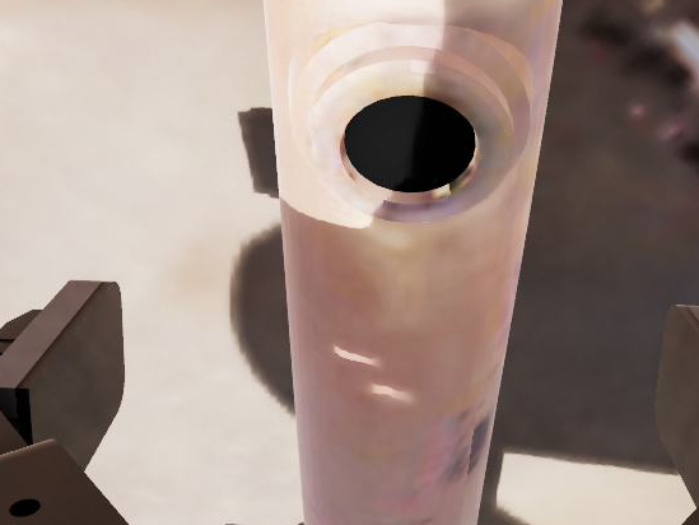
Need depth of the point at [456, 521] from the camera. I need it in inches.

7.9

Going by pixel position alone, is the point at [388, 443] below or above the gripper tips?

below

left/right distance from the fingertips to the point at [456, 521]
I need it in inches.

0.6 to the right

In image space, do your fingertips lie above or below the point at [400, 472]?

above

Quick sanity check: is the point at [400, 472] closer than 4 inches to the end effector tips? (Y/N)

Y

